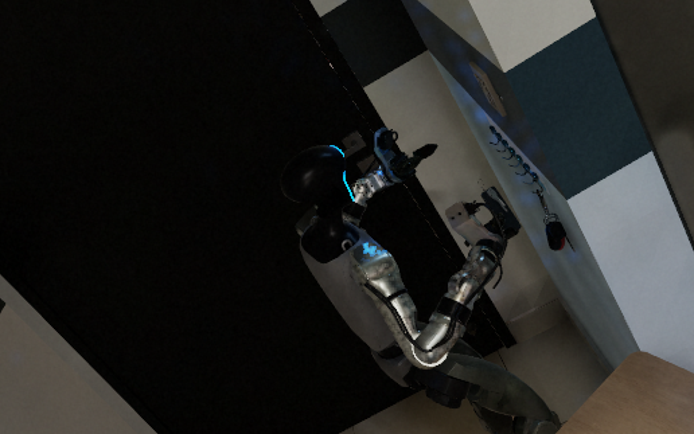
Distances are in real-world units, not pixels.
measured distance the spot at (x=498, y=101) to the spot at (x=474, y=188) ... 1.06 meters
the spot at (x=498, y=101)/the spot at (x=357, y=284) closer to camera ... the spot at (x=498, y=101)
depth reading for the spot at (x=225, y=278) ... 2.29 meters
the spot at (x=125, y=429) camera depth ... 2.49 meters
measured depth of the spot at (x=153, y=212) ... 2.16 meters
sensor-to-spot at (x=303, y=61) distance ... 2.00 meters
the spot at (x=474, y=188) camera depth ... 2.23 meters
